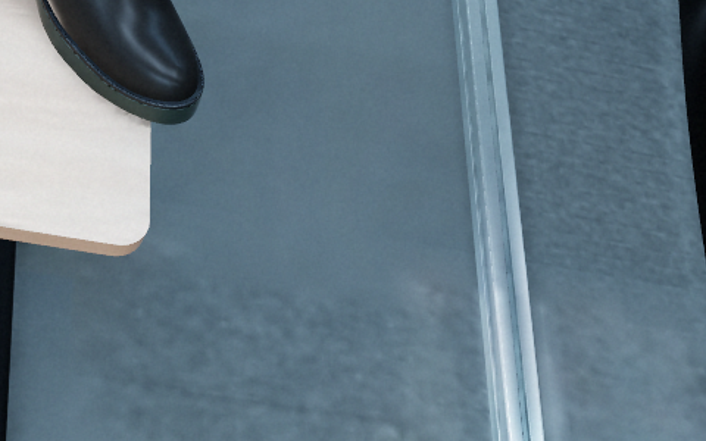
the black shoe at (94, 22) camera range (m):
1.55
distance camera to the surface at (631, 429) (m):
2.52
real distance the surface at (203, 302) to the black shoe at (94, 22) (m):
0.89
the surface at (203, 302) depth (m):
2.40
